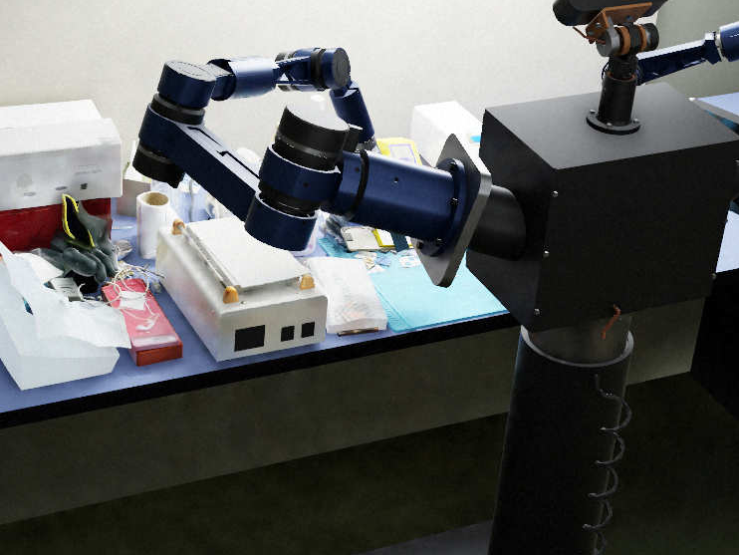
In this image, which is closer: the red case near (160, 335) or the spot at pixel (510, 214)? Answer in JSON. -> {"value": "spot at pixel (510, 214)"}
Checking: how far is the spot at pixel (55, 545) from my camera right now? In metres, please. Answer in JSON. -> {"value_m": 3.45}
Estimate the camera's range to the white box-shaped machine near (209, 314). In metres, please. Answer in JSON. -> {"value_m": 2.70}
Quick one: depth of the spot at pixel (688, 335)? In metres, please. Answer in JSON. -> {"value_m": 4.11}
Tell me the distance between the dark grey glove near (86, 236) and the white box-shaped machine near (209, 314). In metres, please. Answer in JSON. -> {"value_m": 0.29}
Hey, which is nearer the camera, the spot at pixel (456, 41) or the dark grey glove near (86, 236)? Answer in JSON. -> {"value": "dark grey glove near (86, 236)"}
